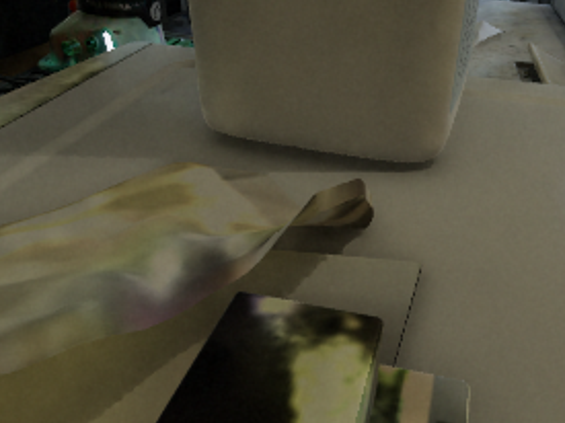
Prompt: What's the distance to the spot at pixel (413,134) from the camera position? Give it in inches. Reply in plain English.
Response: The distance from the camera to the spot at pixel (413,134) is 11.9 in.

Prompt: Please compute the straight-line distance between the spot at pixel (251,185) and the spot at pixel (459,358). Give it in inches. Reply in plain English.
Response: The Euclidean distance from the spot at pixel (251,185) to the spot at pixel (459,358) measures 6.0 in.

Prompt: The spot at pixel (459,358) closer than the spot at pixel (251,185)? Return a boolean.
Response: true

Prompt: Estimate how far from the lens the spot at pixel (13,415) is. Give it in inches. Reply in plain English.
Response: The distance between the lens and the spot at pixel (13,415) is 7.0 in.

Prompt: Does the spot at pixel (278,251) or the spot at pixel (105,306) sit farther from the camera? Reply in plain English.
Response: Of the two, the spot at pixel (278,251) and the spot at pixel (105,306), the farther is the spot at pixel (278,251).

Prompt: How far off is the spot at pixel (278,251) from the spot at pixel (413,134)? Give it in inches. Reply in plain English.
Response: A straight line from the spot at pixel (413,134) to the spot at pixel (278,251) would be 4.5 in long.

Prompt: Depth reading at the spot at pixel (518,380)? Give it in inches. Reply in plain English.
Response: From the lens, the spot at pixel (518,380) is about 7.1 in away.

